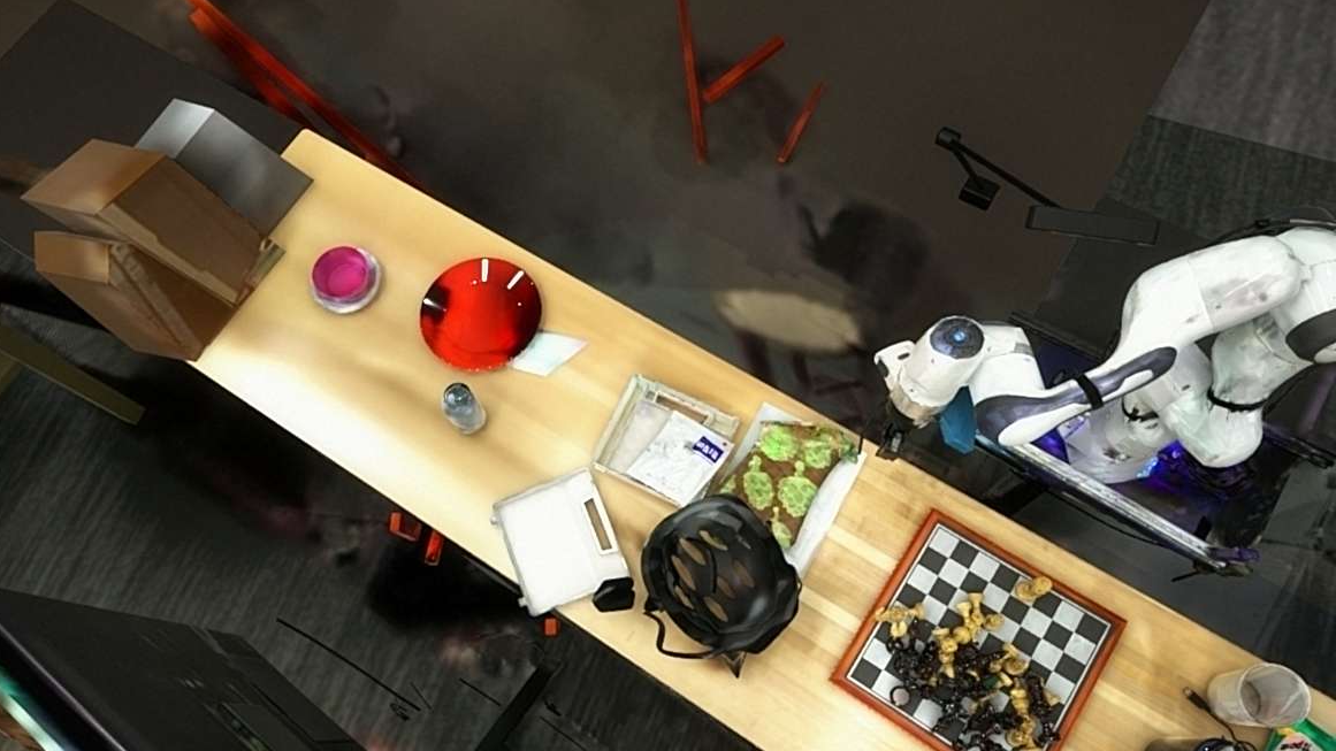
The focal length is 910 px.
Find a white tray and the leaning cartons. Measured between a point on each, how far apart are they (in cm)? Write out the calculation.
White tray: at (557, 566), depth ≈ 172.7 cm
Leaning cartons: at (91, 274), depth ≈ 163.4 cm
Difference in the image plane ≈ 99.3 cm
Depth difference = 172.7 − 163.4 = 9.3 cm
Straight-line distance = √(difference in the image plane² + depth difference²) = √(99.3² + 9.3²) = 99.7 cm
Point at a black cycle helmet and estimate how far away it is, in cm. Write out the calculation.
Location: (748, 626)
Edge pixels: (655, 645), (768, 527)
Apparent size = √((768 − 655)² + (645 − 527)²) = 163 px
Actual size ≈ 27.8 cm
Distance from the camera = focal length × actual size / apparent size = 910 × 27.8 / 163 = 155.2 cm
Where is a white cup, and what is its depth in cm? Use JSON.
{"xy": [1228, 699], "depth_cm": 147.3}
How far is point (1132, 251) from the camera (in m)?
1.97
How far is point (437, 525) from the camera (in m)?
1.78
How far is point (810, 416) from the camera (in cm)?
177.9
